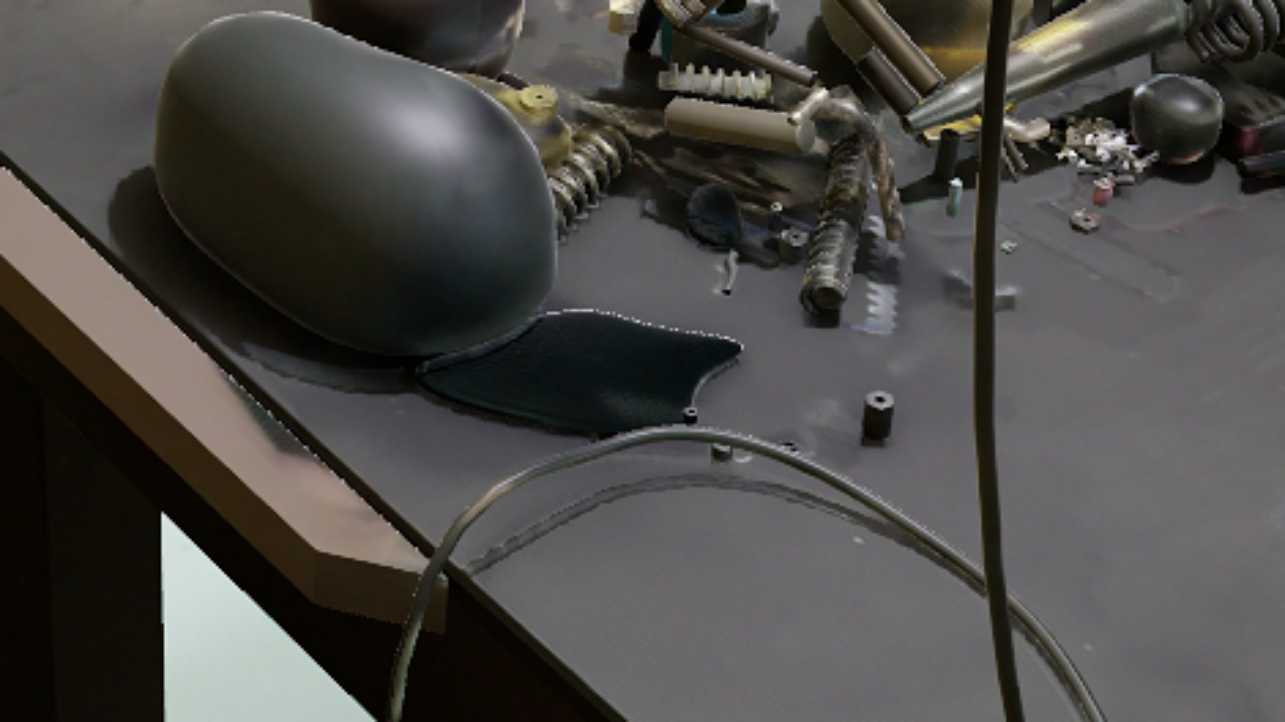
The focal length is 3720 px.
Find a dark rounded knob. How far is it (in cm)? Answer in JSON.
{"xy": [1163, 113], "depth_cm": 112.1}
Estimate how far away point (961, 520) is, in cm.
100.5
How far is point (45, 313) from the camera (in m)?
1.09
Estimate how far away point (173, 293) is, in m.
1.08
